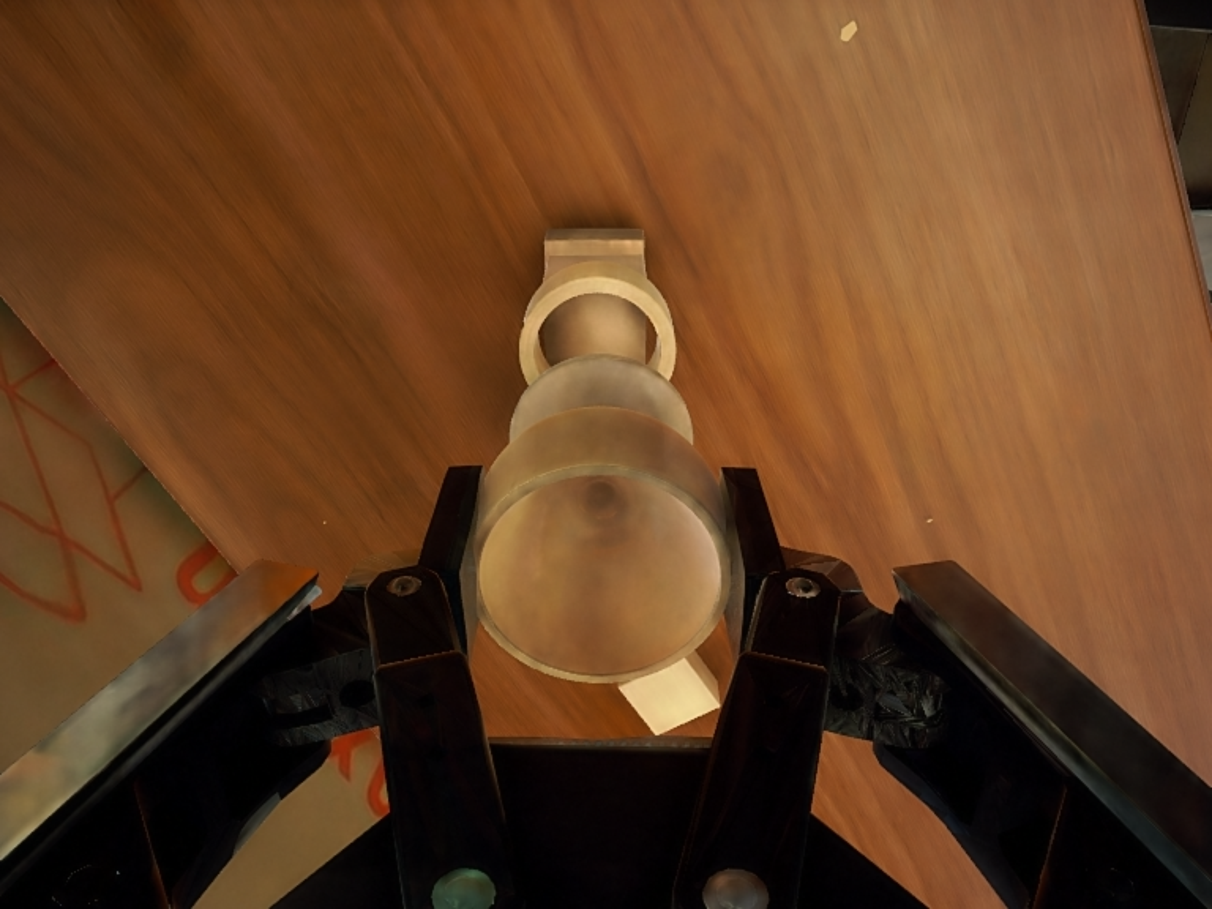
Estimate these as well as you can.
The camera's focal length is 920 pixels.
Camera distance of the wooden goblet, in m? Tell me briefly. Answer: Looks like 0.185 metres.
Camera distance of the light wooden ring, in m? Tell me briefly. Answer: Looks like 0.230 metres.
How much does the wooden goblet measure along its longest side, in m? Tell me briefly. Answer: Probably 0.070 metres.
Could you tell me the width of the wooden goblet, in m? Tell me briefly. Answer: About 0.043 metres across.
distance the wooden goblet located at column 559, row 535 and the light wooden ring located at column 589, row 273
[m] Tell me briefly. Answer: Best guess: 0.076 metres.
